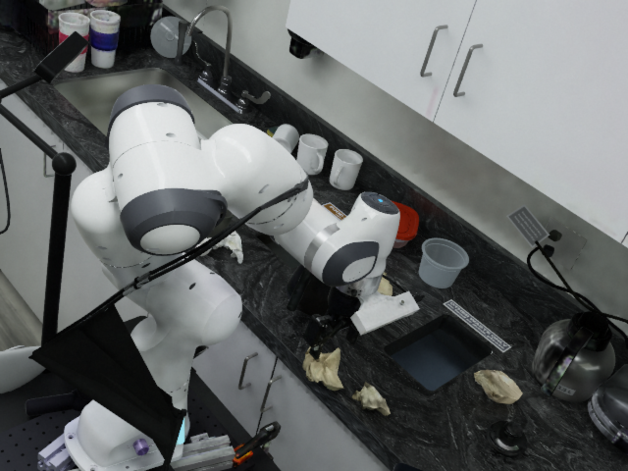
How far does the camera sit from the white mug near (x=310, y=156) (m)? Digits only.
2.05
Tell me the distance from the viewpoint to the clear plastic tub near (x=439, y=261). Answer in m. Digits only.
1.87
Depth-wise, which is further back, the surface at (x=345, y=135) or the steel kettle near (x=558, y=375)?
surface at (x=345, y=135)
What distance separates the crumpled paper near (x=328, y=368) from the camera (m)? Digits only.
1.43
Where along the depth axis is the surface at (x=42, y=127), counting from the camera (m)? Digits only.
2.13
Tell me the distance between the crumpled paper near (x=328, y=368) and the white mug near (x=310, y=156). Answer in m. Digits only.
0.78
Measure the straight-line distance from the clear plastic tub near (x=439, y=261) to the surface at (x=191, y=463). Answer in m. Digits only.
0.83
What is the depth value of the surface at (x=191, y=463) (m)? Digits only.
1.33
